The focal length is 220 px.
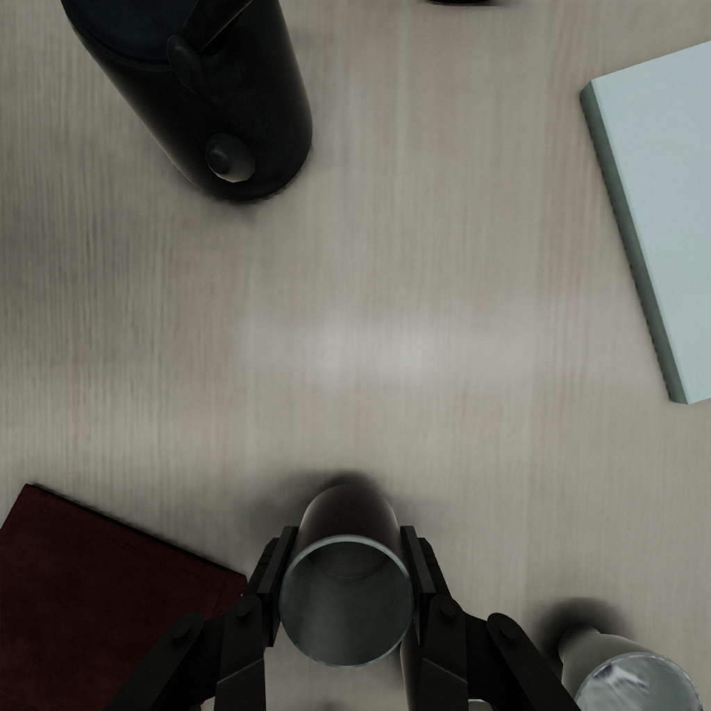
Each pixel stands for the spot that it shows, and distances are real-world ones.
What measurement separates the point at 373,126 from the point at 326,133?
0.031 m

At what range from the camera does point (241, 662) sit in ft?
0.225

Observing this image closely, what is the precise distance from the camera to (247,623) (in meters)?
0.078

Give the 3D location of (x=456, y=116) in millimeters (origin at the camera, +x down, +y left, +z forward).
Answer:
(-155, -66, 146)

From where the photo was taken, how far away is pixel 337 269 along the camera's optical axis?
14.8cm

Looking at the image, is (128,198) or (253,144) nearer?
(253,144)

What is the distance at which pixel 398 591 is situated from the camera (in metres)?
0.110

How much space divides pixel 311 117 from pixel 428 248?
0.107m

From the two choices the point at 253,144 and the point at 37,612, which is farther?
the point at 37,612

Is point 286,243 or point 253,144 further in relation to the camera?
point 286,243

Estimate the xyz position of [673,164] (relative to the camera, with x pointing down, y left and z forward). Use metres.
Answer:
(-0.119, -0.198, 0.140)

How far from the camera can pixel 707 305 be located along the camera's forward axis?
142 mm

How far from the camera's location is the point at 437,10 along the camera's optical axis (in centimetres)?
14.4

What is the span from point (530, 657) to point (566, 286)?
0.182m

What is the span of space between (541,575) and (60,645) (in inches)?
12.66

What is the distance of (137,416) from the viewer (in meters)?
0.149

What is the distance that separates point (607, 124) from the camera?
0.139 meters
